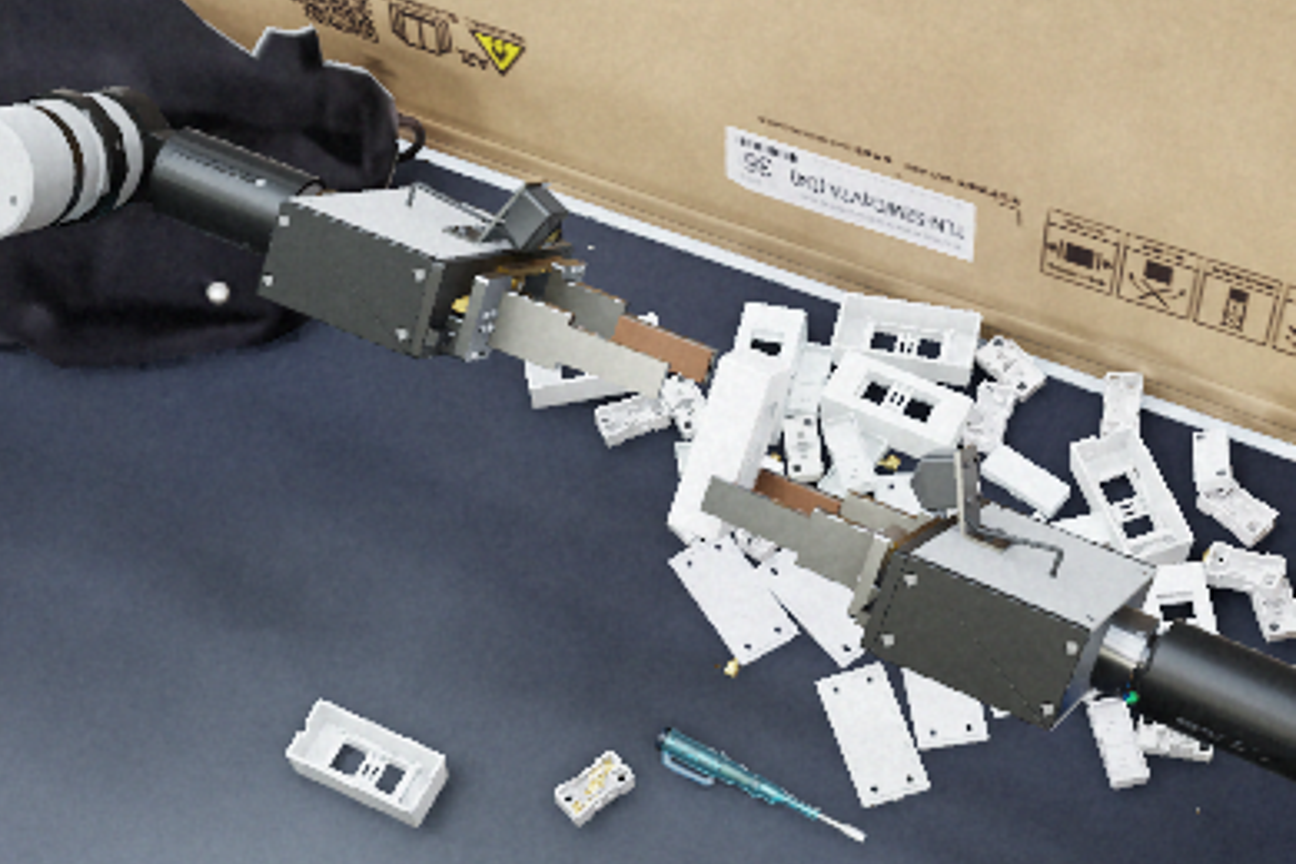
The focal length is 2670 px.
[request] I want to know how far the long white plate at (872,746) is from the camera. I need it in meters. Answer in a sentence.
[reply] Its depth is about 1.40 meters.
[request] What distance is the white housing at (719,443) from the camera at (meters)? Tell me briefly.
[reply] 1.14 meters from the camera.
[request] How wide is the long white plate at (872,746), so I know how far to open the claw (meters)? Tell me briefly.
[reply] Close to 0.04 meters.
[request] Give the 3D distance separating the white open housing at (1174,540) and the long white plate at (872,746). I need it in meters. Tell me briefly.
[reply] Close to 0.20 meters.
